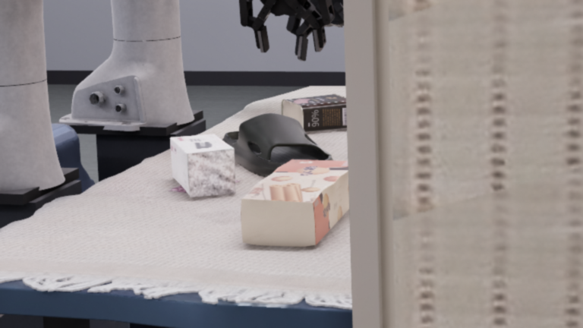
Input: Which of the white box at (x=195, y=168) and point (x=362, y=124) is at the greater distance from the camera?
(A) the white box at (x=195, y=168)
(B) point (x=362, y=124)
Output: A
Input: Which of point (x=340, y=180) and point (x=367, y=224) is at the greater distance from the camera?
(A) point (x=340, y=180)
(B) point (x=367, y=224)
Output: A
Input: Which of point (x=107, y=215) and point (x=400, y=201) is at the greater distance from the camera?
(A) point (x=400, y=201)
(B) point (x=107, y=215)
Output: B
Input: Which of point (x=574, y=87) and point (x=221, y=307) is at the greater distance from the camera?
(A) point (x=574, y=87)
(B) point (x=221, y=307)
Output: B
Input: Please give distance of point (x=221, y=307) from the white box at (x=195, y=168).
(A) 1.0 m
(B) 4.3 m
(C) 0.5 m
(D) 2.0 m
Output: C
Input: How far would I have to move to get from point (x=367, y=224) to point (x=340, y=180) in a straight line?
(A) 0.3 m
(B) 0.2 m
(C) 0.4 m
(D) 0.7 m
Output: C
Input: What is the distance between point (x=400, y=201) and point (x=574, y=87), measured point to point?
(A) 0.4 m
(B) 0.2 m
(C) 0.1 m
Output: B
Input: Measure point (x=362, y=124) to point (x=107, y=215), straight line.
(A) 0.2 m
(B) 0.4 m
(C) 0.6 m
Output: C
